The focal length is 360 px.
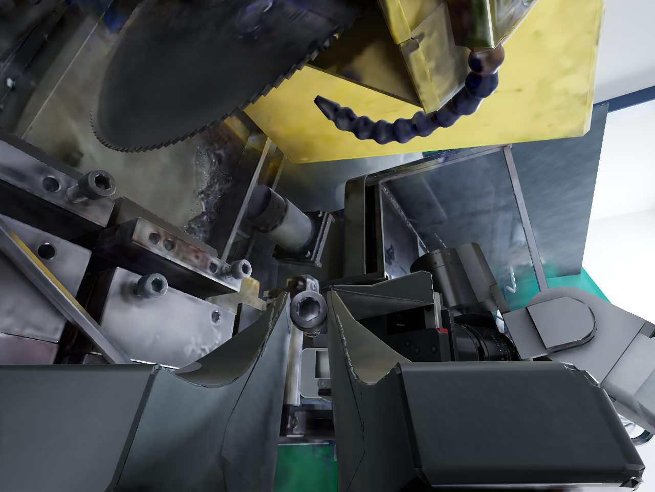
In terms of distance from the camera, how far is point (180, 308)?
0.263m

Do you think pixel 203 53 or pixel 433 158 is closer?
pixel 203 53

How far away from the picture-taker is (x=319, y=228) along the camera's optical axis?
3.439 ft

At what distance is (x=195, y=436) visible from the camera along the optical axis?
1.80 inches

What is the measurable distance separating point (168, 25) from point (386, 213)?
1526 mm

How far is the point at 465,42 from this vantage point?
0.160m

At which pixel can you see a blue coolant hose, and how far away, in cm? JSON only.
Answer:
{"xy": [367, 129], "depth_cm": 23.5}

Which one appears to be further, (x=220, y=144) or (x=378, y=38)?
(x=220, y=144)

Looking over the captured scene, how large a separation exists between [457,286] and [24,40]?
611 millimetres

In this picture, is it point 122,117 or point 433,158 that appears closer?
point 122,117

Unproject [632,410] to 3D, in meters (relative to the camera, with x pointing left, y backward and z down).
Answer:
(-0.197, -0.232, 0.106)

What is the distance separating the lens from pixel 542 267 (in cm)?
125.3

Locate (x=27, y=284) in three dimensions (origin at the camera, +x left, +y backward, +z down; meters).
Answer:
(0.154, -0.184, 0.020)

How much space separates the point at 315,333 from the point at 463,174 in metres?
1.756

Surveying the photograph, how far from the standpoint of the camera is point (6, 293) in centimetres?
17.6

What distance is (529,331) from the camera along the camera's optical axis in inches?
10.38

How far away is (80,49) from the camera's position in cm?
53.7

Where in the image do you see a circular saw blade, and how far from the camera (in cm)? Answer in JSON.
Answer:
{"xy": [165, 53], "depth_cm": 33.2}

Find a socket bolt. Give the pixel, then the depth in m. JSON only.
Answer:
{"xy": [309, 319], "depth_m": 0.150}

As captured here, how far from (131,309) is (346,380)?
0.201 meters
